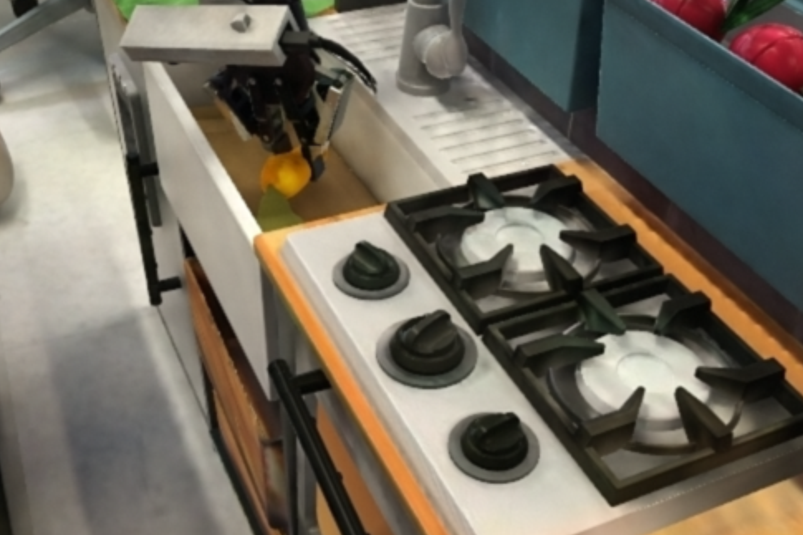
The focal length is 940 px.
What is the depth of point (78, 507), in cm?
119.5
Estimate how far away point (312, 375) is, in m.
0.635
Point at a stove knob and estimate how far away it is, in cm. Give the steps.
Position in the image: (418, 353)
Opposite edges: (395, 362), (458, 331)
Span in pixels = sqrt((458 - 395)^2 + (362 - 331)^2) = 70 px
Actual span ≈ 4.1 cm
Depth = focal length * actual span / span in pixels = 940 * 4.1 / 70 = 55.1 cm
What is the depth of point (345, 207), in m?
0.848
